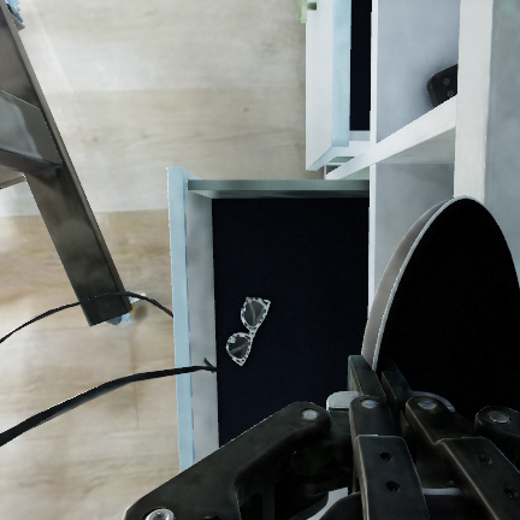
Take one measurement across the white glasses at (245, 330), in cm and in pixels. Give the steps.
Physical size ≈ 11.5 cm
Endpoints: (233, 359), (259, 298)
Size in pixels = √((259 - 233)² + (359 - 298)²) = 66 px
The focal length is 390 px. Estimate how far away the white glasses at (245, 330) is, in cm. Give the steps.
Depth = focal length × physical size / size in pixels = 390 × 11.5 / 66 = 68.0 cm
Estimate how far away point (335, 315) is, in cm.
70.0
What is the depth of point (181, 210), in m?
0.419
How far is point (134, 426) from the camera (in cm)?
83.4
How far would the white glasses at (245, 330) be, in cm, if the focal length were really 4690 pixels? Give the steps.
Depth = focal length × physical size / size in pixels = 4690 × 11.5 / 66 = 817.2 cm
